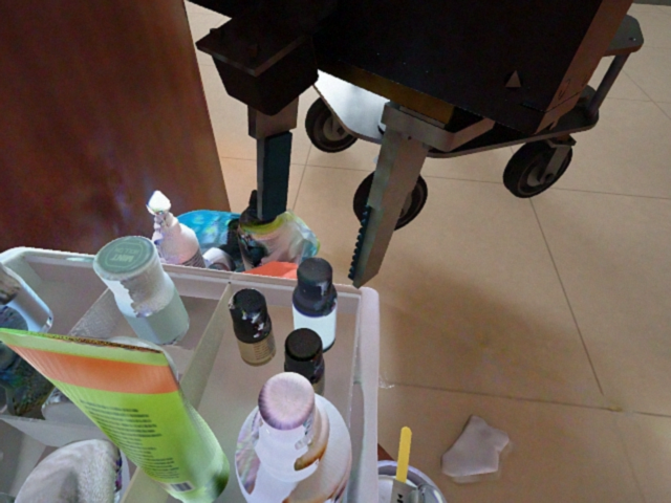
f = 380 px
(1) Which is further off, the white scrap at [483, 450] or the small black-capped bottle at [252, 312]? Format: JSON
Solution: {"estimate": "white scrap"}
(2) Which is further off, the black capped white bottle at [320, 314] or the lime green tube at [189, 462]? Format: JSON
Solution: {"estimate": "black capped white bottle"}
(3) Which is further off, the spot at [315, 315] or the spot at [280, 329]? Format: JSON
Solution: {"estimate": "spot at [280, 329]"}
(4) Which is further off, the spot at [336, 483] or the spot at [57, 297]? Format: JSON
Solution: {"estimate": "spot at [57, 297]"}
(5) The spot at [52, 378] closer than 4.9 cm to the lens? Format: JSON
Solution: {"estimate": false}
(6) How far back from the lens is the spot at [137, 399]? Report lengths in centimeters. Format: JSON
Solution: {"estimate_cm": 10.9}
